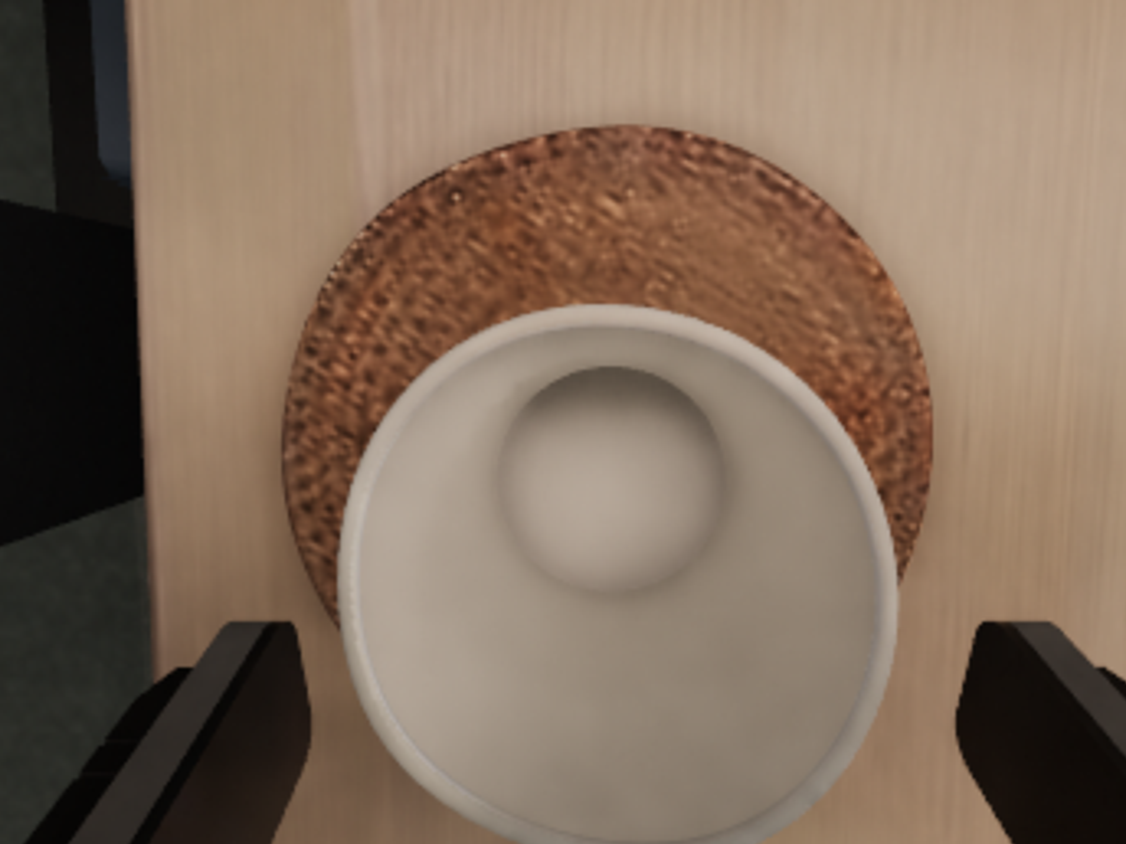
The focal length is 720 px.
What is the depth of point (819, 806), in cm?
18.4
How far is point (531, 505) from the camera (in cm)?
16.6
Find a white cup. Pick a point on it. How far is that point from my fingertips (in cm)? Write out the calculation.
Where the fingertips would meet: at (633, 645), depth ≈ 9.8 cm
White cup: at (659, 613), depth ≈ 15.3 cm
Forward = object depth − fingertip depth = 15.3 − 9.8 = 5.5 cm
Right of the fingertips ≈ 1.0 cm
Down from the fingertips ≈ 1.2 cm
Distance = √(forward² + right² + down²) = √(5.5² + 1.0² + 1.2²) = 5.7 cm
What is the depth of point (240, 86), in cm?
17.1
